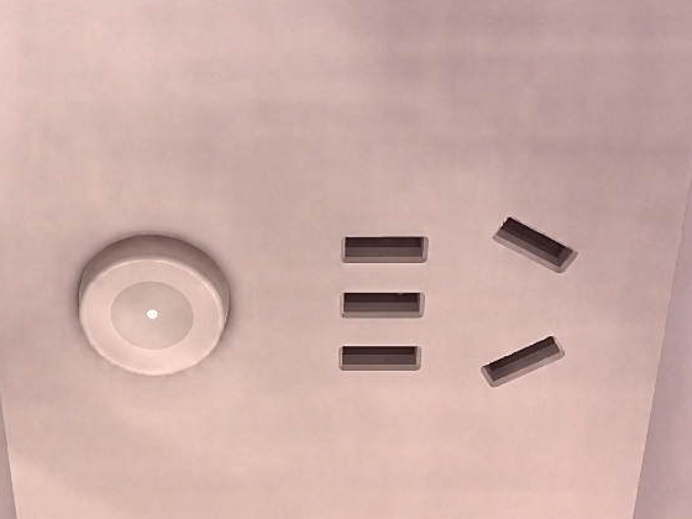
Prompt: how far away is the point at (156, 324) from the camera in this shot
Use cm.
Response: 13.9 centimeters.

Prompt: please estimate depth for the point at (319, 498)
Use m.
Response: 0.154 meters.

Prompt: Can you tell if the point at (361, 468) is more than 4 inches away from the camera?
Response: Yes.

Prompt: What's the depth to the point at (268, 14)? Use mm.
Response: 124 millimeters.

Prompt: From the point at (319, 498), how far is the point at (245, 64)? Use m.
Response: 0.051 meters.

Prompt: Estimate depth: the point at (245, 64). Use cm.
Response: 12.7 centimeters.

